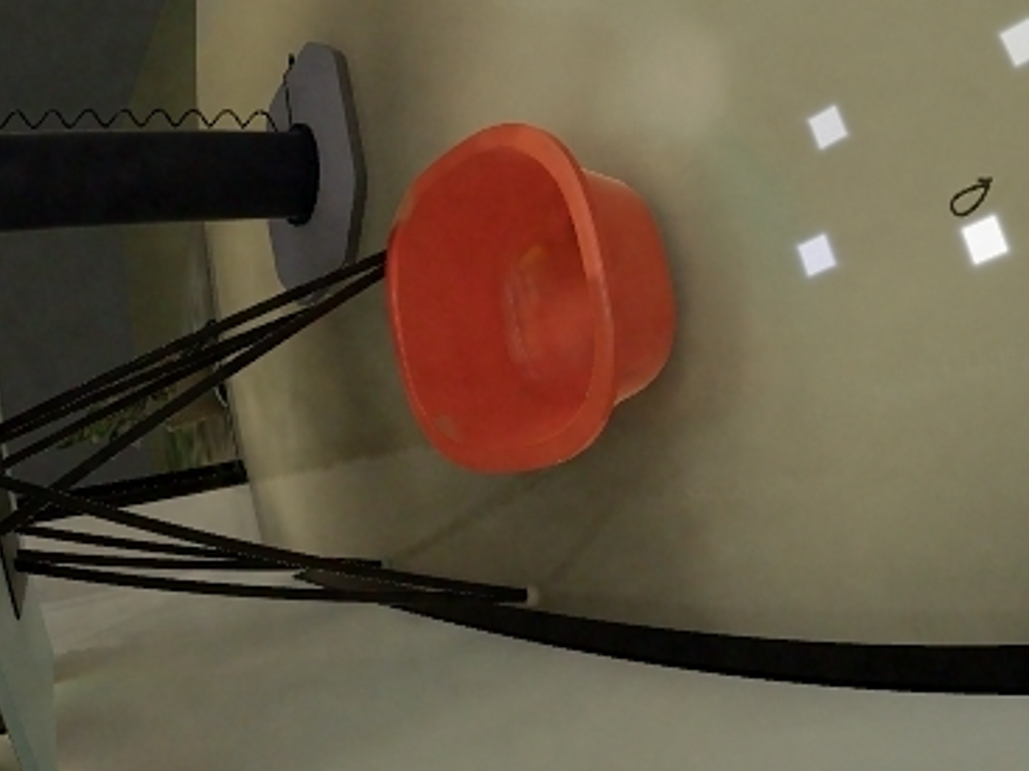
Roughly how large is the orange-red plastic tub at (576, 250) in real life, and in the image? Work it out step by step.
True size: about 33.9 cm
Opposite edges: (486, 128), (569, 459)
Size in pixels = sqrt((569 - 486)^2 + (459 - 128)^2) = 341 px
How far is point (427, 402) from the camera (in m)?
0.898
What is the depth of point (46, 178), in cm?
99.9
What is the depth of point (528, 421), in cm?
88.0
